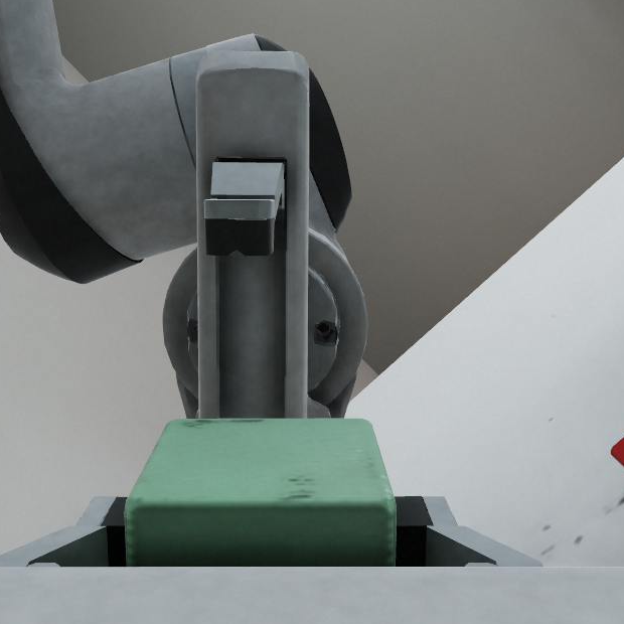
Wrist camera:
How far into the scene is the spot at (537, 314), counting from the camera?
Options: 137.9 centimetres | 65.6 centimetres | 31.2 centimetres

65.6 centimetres

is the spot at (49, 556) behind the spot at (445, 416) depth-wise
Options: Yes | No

No

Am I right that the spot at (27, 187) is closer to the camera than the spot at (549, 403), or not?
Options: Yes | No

Yes

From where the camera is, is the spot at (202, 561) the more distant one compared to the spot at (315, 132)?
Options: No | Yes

No

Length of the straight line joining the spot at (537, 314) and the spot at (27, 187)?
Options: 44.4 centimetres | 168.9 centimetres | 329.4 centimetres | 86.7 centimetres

44.4 centimetres

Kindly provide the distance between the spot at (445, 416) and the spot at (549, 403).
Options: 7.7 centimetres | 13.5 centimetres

13.5 centimetres

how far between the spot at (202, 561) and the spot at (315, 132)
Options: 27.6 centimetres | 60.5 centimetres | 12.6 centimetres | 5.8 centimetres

27.6 centimetres

